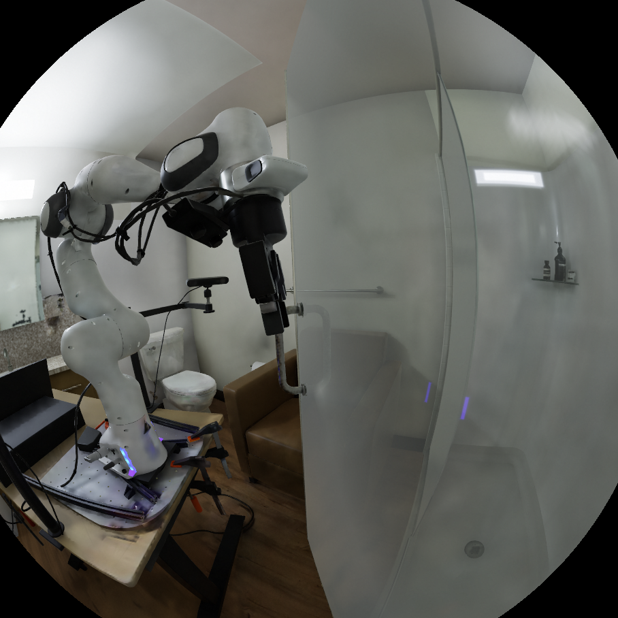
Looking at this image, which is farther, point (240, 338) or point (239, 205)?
point (240, 338)

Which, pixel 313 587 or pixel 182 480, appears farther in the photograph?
pixel 313 587

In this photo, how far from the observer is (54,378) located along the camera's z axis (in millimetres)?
876

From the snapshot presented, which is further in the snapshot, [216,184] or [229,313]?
[229,313]

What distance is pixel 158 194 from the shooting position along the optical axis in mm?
310

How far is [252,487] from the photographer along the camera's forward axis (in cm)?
120.6

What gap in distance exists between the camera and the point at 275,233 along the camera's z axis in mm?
294

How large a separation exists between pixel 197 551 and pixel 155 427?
785 mm

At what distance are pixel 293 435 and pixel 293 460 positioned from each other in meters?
0.129

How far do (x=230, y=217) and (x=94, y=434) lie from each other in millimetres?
810

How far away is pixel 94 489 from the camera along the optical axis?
31.6cm

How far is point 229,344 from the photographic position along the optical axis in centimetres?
213.4

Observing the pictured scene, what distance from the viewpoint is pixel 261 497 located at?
44.31 inches

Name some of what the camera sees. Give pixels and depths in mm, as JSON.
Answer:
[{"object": "laptop", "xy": [30, 387], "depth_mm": 497}]

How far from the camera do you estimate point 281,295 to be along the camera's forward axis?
1.159ft

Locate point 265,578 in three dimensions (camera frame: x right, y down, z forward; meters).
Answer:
(-0.176, 1.181, 0.595)

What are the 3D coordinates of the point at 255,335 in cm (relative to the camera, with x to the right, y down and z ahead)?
(-43.7, 21.9, 196.9)

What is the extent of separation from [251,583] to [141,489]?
2.684ft
